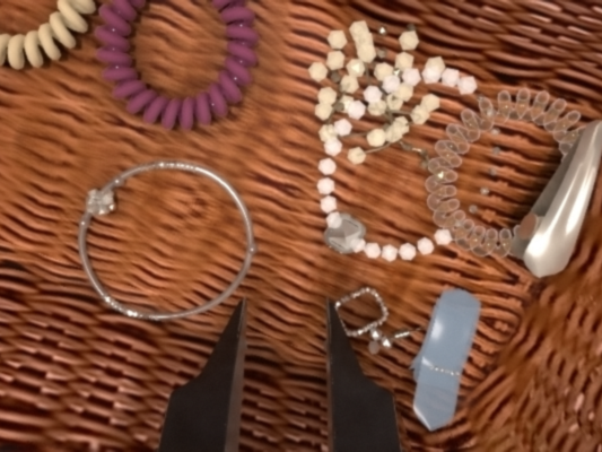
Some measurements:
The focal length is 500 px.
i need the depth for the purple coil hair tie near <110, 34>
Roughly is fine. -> 15 cm
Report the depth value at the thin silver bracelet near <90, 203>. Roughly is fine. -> 17 cm
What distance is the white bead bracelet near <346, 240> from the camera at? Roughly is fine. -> 16 cm
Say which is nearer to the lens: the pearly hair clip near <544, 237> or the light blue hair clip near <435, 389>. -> the pearly hair clip
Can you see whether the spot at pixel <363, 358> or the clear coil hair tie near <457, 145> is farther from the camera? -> the spot at pixel <363, 358>
